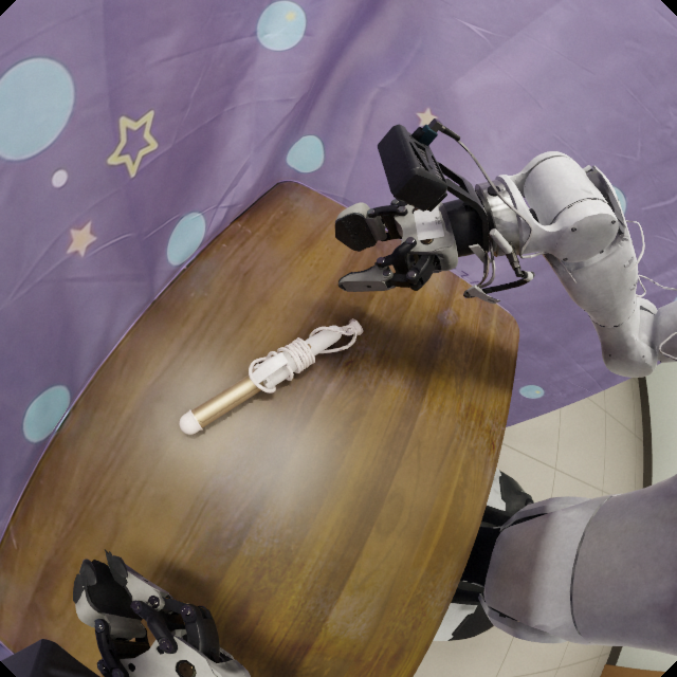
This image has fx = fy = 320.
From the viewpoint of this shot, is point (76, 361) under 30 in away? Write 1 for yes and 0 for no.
1
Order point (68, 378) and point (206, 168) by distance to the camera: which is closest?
Point (68, 378)
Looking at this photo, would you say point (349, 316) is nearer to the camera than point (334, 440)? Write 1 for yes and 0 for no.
0
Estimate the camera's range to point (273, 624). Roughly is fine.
11 in
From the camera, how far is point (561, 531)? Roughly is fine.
12 in
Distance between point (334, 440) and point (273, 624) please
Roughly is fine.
10 in
